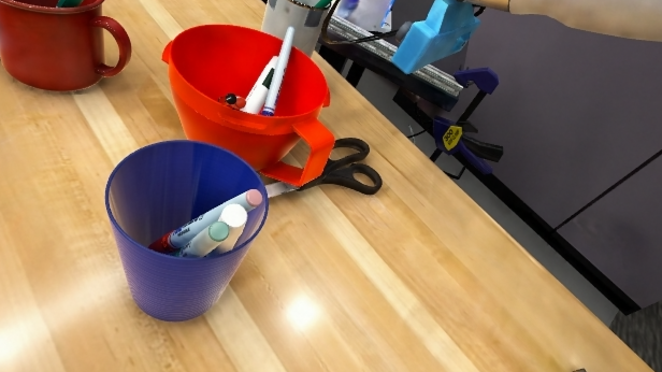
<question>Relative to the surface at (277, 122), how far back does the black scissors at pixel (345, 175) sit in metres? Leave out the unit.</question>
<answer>0.093</answer>
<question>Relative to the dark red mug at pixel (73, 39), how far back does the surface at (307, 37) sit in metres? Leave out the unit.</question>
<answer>0.142</answer>
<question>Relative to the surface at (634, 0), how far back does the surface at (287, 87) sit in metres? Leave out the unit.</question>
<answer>0.152</answer>
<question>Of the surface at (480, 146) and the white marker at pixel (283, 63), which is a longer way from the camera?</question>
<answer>surface at (480, 146)</answer>
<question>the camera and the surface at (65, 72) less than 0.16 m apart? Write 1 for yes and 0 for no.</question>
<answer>0</answer>
